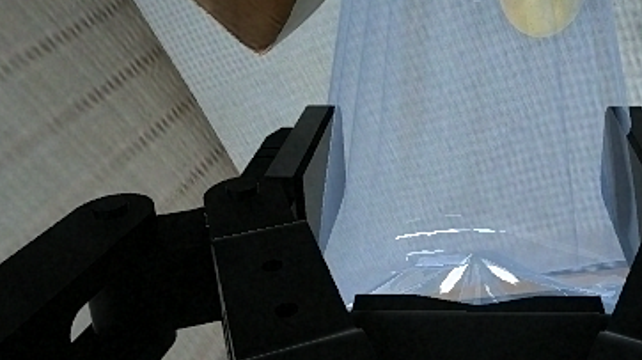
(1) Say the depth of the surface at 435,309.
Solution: approx. 0.087 m
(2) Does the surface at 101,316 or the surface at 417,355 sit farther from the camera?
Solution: the surface at 101,316
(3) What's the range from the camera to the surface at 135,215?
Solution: approx. 0.111 m
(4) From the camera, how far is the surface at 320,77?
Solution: approx. 0.694 m
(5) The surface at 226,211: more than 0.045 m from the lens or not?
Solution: yep
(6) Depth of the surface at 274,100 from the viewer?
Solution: approx. 0.732 m
